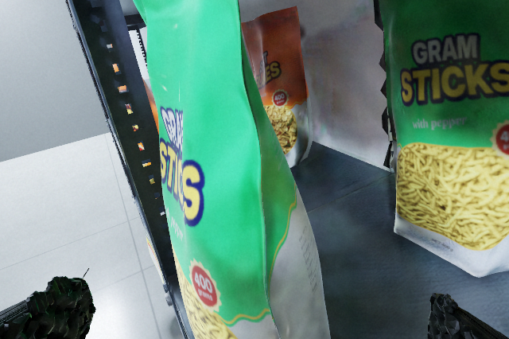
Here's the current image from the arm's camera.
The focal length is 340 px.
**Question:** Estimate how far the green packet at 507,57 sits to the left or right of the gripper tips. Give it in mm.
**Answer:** Right: 172 millimetres

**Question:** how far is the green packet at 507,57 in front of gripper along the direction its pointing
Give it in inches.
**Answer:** 7.3 inches

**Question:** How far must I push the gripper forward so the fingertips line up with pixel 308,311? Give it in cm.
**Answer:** 8.2 centimetres

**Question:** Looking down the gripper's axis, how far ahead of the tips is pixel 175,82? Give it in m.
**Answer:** 0.107 metres

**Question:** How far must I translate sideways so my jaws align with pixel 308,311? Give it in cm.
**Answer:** Right: 2.3 centimetres

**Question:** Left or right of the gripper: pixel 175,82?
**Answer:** Left

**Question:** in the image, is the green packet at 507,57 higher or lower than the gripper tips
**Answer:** Higher

